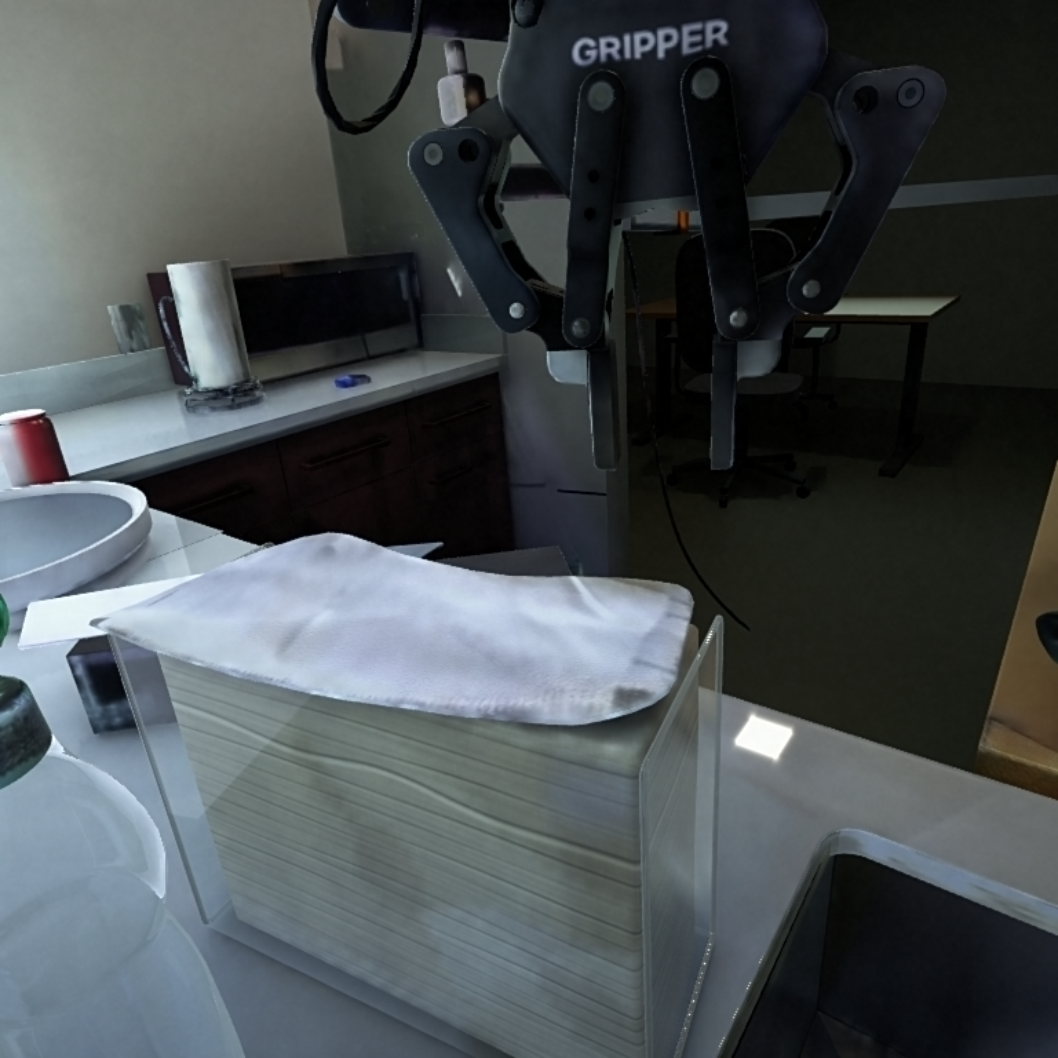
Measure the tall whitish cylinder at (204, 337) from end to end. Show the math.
Real size ≈ 25.0 cm
Opposite edges: (190, 263), (214, 388)
Size in the image = √((214 − 190)² + (388 − 263)²) = 127 px
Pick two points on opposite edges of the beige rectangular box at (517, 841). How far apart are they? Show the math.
Real size ≈ 25.0 cm
Opposite edges: (179, 852), (717, 835)
Size in the image = √((717 − 179)² + (852 − 835)²) = 538 px
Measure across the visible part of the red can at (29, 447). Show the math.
Real size ≈ 9.7 cm
Opposite edges: (18, 411), (41, 484)
Size in the image = √((41 − 18)² + (484 − 411)²) = 77 px
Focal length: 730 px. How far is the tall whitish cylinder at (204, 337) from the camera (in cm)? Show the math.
Depth = focal length × real size ÷ size in the image = 730 × 25.0 ÷ 127 = 143.7 cm
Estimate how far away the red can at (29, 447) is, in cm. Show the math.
Depth = focal length × real size ÷ size in the image = 730 × 9.7 ÷ 77 = 92.0 cm
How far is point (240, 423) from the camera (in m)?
1.446
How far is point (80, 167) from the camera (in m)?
1.639
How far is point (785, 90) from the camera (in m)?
0.180
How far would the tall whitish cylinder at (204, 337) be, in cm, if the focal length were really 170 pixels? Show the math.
Depth = focal length × real size ÷ size in the image = 170 × 25.0 ÷ 127 = 33.5 cm
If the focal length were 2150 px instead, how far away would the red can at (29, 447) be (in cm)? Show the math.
Depth = focal length × real size ÷ size in the image = 2150 × 9.7 ÷ 77 = 270.8 cm
